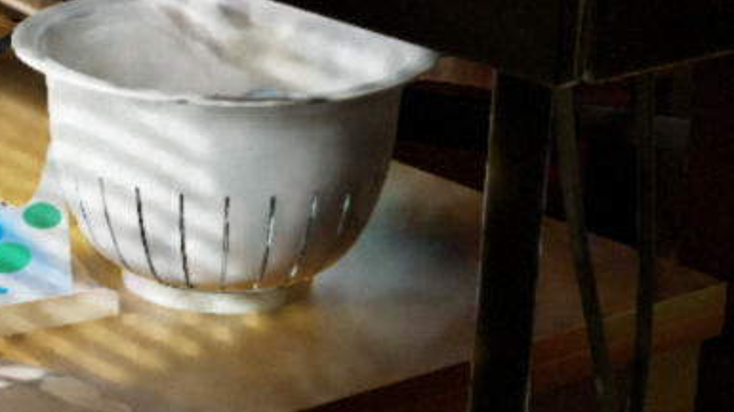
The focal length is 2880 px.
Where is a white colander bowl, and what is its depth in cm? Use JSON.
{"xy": [168, 29], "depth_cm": 190.8}
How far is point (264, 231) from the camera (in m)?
1.730
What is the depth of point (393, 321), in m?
1.779
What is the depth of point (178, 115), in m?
1.700
